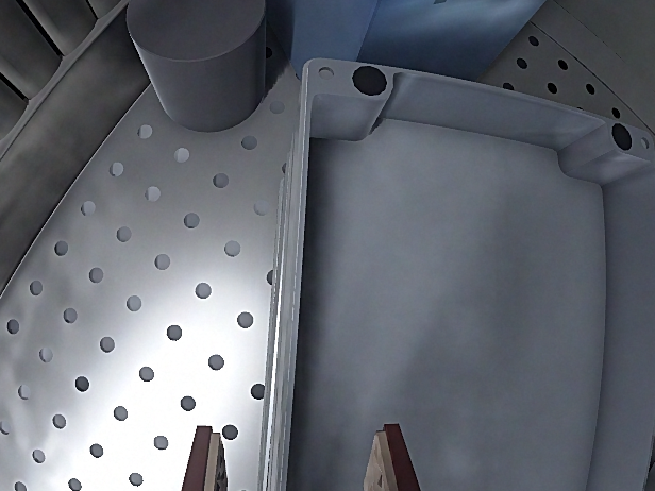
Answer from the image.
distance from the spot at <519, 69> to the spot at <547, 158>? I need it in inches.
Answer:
Approximately 8.3 inches.
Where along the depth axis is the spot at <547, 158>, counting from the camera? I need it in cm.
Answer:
Approximately 20.9 centimeters.
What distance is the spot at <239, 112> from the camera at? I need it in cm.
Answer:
Approximately 30.9 centimeters.
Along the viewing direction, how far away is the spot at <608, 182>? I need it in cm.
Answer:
Approximately 20.5 centimeters.
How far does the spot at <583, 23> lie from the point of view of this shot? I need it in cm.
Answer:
Approximately 39.7 centimeters.
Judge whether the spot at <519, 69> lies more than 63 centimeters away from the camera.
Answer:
No.
